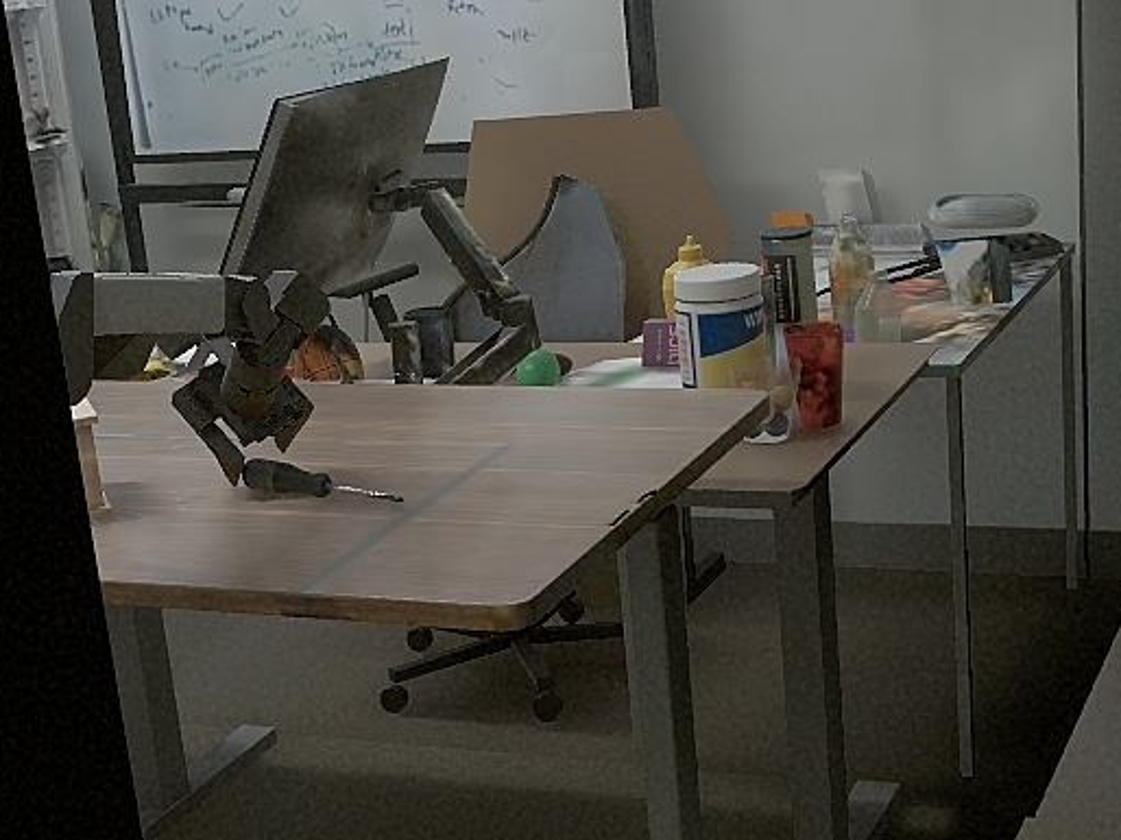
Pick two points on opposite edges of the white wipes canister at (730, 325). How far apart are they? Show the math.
Physical size: about 11.9 cm
Endpoints: (676, 330), (765, 322)
Size in pixels = sqrt((765 - 676)^2 + (330 - 322)^2) = 89 px
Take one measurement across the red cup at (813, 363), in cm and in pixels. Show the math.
Physical size: about 14.3 cm
Endpoints: (813, 321), (813, 427)
Size in pixels = 427 - 321 = 106 px
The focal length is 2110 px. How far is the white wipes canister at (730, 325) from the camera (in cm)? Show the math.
Depth = focal length * physical size / size in pixels = 2110 * 11.9 / 89 = 282.1 cm
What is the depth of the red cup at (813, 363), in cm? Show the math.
Depth = focal length * physical size / size in pixels = 2110 * 14.3 / 106 = 284.7 cm
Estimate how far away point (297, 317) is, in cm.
216.4
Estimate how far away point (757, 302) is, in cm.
278.9
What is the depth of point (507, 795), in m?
3.539
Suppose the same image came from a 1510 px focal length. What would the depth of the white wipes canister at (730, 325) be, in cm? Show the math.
Depth = focal length * physical size / size in pixels = 1510 * 11.9 / 89 = 201.9 cm
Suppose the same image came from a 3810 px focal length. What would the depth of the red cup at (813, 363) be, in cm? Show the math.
Depth = focal length * physical size / size in pixels = 3810 * 14.3 / 106 = 514.0 cm
